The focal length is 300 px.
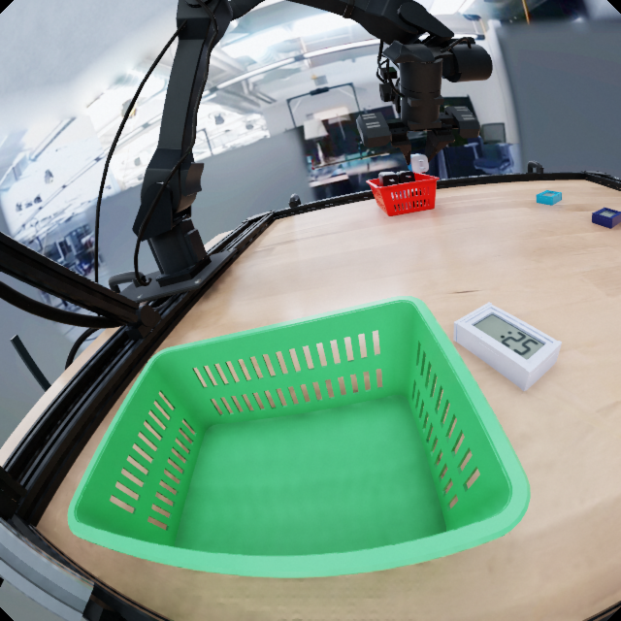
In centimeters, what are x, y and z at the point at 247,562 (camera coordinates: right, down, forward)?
(-1.4, 5.7, 4.9)

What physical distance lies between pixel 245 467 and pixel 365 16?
0.464 m

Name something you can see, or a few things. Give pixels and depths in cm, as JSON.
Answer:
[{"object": "red basket", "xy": [424, 181], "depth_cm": 42.2}, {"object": "green basket", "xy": [290, 505], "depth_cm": 10.9}]

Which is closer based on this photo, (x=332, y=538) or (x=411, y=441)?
(x=332, y=538)

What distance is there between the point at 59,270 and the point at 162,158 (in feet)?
0.635

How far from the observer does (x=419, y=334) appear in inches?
4.74

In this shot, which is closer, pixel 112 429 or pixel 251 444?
pixel 112 429

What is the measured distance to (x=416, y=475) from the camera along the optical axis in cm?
10.7

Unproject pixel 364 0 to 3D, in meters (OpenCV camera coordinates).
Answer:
(0.065, -0.376, 0.212)

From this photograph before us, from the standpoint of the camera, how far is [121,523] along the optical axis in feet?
0.258

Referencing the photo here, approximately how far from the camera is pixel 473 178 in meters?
0.572

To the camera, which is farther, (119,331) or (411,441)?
(119,331)

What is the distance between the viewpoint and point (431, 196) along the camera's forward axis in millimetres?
441

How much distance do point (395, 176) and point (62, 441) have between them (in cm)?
59.9

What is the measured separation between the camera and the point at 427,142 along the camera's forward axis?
1.327 ft

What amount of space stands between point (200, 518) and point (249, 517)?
0.026m

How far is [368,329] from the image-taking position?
0.137 metres

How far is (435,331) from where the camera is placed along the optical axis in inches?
4.14
